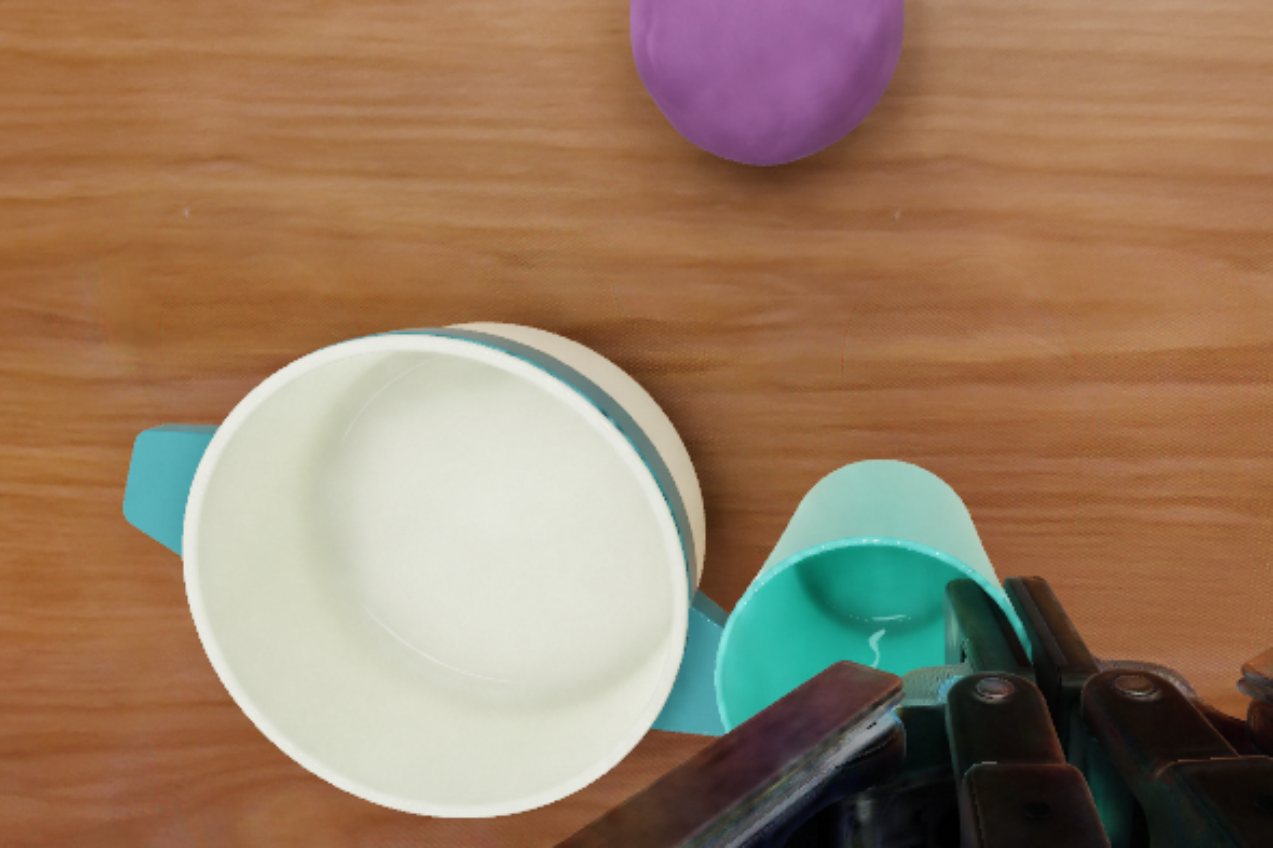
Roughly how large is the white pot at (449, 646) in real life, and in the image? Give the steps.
Physical size ≈ 13.0 cm
Opposite edges: (211, 663), (694, 474)
Size in pixels = √((694 − 211)² + (663 − 474)²) = 519 px
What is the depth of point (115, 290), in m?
0.29
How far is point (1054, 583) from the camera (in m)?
0.29
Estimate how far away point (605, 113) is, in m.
0.27
